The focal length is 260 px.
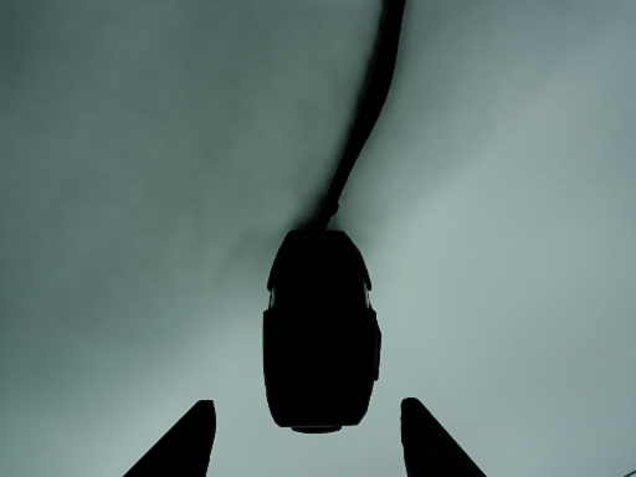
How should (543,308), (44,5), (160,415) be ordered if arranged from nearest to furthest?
(44,5) < (543,308) < (160,415)

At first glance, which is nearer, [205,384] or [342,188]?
[342,188]

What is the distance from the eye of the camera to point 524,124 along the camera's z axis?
0.470 feet

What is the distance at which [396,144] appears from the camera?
146 millimetres

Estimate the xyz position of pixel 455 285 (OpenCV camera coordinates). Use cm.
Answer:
(9.2, 3.1, 17.1)

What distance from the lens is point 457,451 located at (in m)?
0.065

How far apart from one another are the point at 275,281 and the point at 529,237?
164 mm

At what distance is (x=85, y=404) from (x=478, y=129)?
0.334 m

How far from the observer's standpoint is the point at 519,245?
0.164m

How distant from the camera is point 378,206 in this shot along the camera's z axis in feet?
0.510

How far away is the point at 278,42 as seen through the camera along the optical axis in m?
0.131

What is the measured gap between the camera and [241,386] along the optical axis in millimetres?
194

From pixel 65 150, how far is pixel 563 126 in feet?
0.922

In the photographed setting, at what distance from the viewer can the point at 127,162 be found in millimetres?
147

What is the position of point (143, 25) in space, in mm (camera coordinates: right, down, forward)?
(-87, -107, 128)

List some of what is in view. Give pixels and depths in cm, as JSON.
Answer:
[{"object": "black tape measure", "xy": [319, 319], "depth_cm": 8.9}]

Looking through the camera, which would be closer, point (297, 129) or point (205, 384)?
point (297, 129)

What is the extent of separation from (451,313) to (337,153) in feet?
0.438
